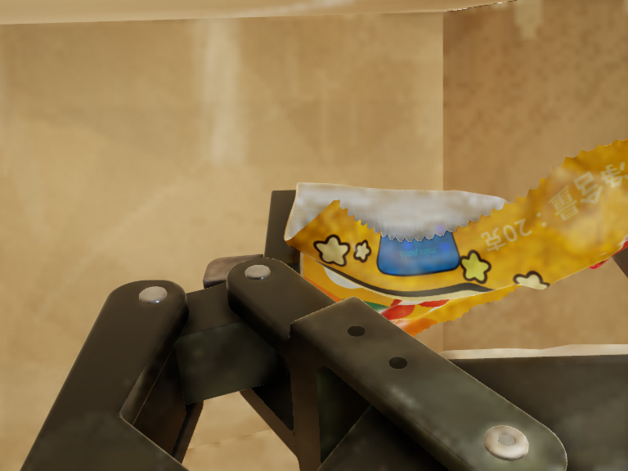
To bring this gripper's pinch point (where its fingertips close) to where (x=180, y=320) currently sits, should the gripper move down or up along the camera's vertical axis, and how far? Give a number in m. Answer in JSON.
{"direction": "down", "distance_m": 0.023}

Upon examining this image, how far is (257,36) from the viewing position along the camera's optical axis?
1.120ft

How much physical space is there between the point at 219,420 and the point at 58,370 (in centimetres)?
9.5

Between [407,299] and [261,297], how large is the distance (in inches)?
1.36

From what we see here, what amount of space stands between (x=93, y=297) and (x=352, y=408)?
26.5cm

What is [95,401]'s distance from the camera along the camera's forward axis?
91 mm

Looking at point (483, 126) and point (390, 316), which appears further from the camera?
point (483, 126)

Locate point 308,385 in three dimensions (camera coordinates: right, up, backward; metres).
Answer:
(-0.001, -0.023, -0.102)

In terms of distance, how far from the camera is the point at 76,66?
31.5 centimetres

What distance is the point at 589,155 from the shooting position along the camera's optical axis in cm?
12.1

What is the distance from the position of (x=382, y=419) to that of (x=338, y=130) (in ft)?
0.95

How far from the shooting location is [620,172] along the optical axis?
0.12 meters

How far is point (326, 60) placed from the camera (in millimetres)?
357

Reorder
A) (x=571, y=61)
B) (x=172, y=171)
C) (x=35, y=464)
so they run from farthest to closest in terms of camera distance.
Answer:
1. (x=172, y=171)
2. (x=571, y=61)
3. (x=35, y=464)

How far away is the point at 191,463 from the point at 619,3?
30.5 centimetres

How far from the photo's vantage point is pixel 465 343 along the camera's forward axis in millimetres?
398

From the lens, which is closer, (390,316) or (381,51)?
(390,316)

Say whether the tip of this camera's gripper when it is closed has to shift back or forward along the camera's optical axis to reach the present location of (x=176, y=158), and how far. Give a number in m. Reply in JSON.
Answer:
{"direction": "forward", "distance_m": 0.168}

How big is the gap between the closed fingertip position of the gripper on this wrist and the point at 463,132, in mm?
208

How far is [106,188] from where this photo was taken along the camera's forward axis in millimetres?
333

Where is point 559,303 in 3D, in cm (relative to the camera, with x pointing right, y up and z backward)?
(11.6, -3.2, -31.2)

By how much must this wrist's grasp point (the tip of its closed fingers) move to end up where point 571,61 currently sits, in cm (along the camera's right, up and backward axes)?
(7.5, 6.7, -11.1)

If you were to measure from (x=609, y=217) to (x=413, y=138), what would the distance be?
0.877 feet

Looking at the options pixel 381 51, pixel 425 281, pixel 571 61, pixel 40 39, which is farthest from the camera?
pixel 381 51

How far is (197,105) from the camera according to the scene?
33.9cm

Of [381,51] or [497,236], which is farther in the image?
[381,51]

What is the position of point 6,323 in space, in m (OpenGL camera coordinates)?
(-0.154, -0.044, -0.330)
